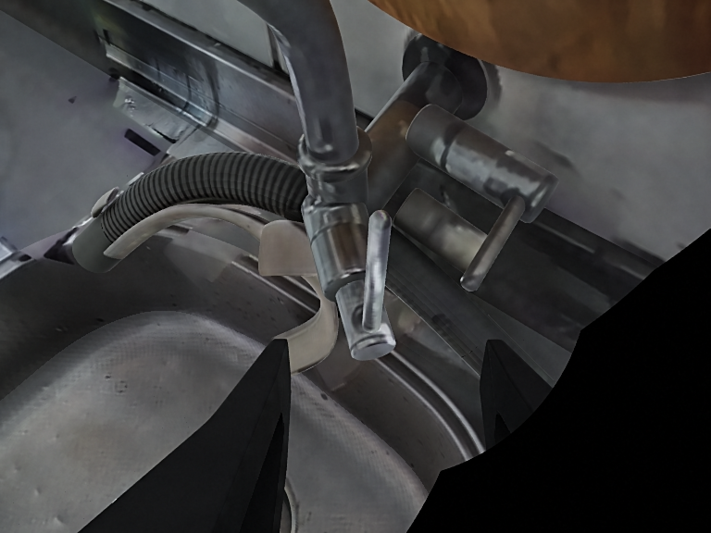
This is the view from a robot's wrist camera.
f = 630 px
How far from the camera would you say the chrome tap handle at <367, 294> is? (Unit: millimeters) 196
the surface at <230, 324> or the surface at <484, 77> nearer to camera surface at <484, 77>
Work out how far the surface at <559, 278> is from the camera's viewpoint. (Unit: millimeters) 312
